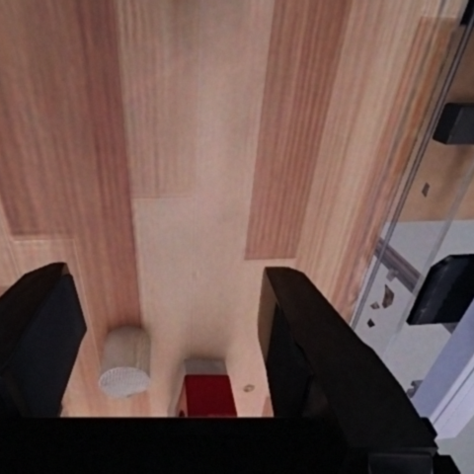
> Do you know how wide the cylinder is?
Somewhere near 2.7 cm.
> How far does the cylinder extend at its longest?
Probably 4.1 cm.
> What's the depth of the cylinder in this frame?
The camera is 18.1 cm from the cylinder.
